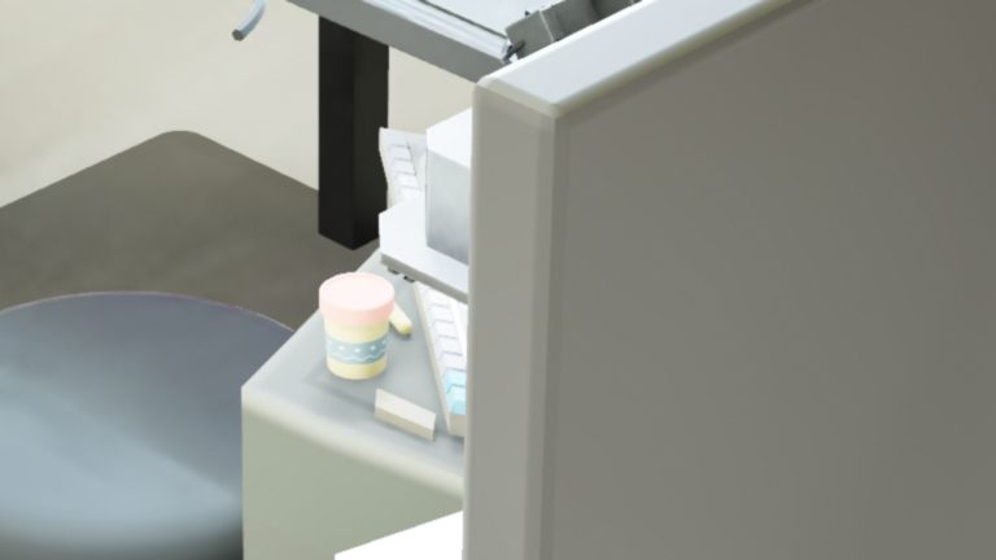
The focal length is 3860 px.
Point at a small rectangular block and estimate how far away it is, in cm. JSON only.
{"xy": [397, 406], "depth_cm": 231.2}
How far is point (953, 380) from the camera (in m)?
1.071
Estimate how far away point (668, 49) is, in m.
0.915
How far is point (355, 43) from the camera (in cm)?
368.3
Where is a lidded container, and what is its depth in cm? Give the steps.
Location: (348, 307)
Edges: (356, 272), (356, 378)
Apparent size = 378 − 272 = 106 px
Real size ≈ 6.5 cm
Distance from the camera = focal length × real size ÷ apparent size = 3860 × 6.5 ÷ 106 = 236.7 cm
